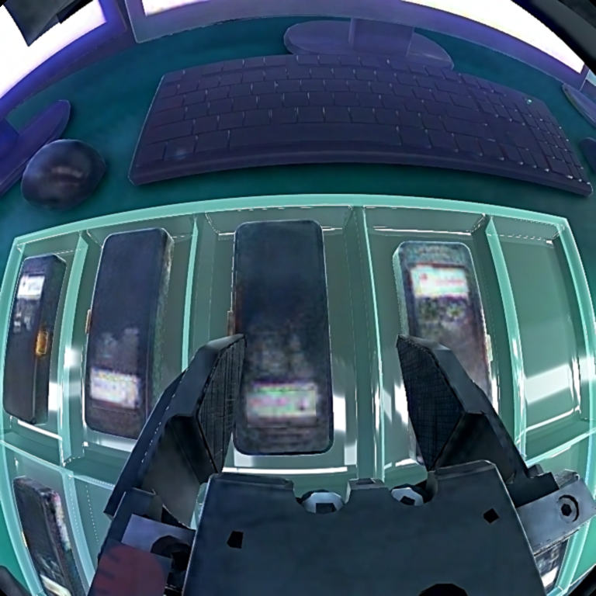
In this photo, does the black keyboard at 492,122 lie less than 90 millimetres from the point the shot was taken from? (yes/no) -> No
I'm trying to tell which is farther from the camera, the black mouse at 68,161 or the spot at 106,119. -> The spot at 106,119
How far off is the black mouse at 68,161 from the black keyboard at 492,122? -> 355 millimetres
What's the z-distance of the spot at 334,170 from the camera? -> 176 millimetres
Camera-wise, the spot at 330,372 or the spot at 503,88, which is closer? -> The spot at 330,372
